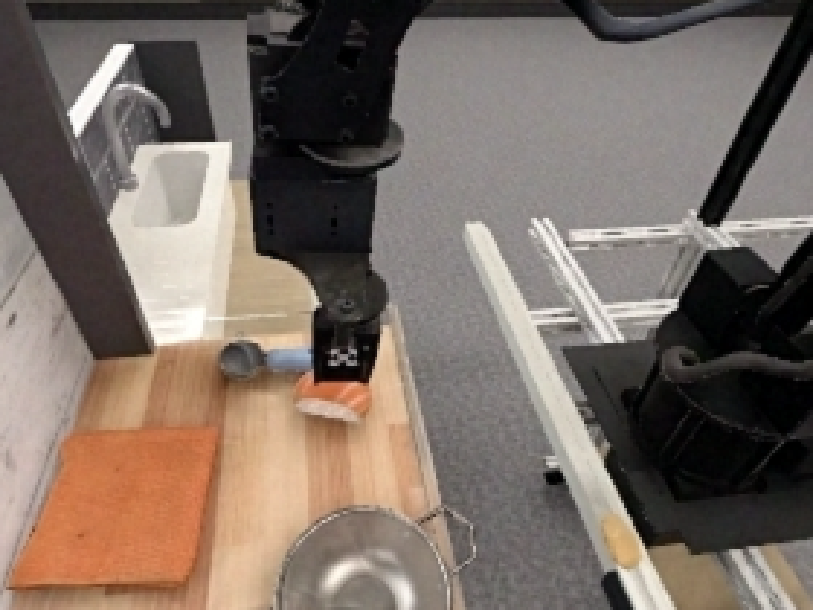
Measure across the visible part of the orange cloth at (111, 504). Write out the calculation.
Actual span ~ 10.5 cm
Endpoints: (111, 429), (111, 586)
Apparent span = 586 - 429 = 157 px
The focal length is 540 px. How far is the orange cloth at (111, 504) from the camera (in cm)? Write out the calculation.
Distance from the camera = focal length * actual span / apparent span = 540 * 10.5 / 157 = 36.1 cm
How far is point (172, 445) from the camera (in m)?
0.376
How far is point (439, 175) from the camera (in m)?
1.881
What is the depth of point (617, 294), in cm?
144.6
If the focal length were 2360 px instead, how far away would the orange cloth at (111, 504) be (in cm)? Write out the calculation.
Distance from the camera = focal length * actual span / apparent span = 2360 * 10.5 / 157 = 157.8 cm
